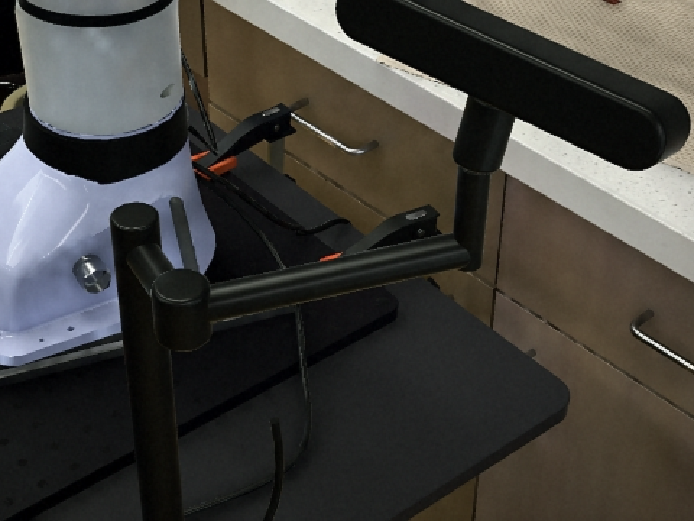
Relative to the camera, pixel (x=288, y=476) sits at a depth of 39.2 inches.
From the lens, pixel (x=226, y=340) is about 42.8 inches away.
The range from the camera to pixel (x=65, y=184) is 39.9 inches.
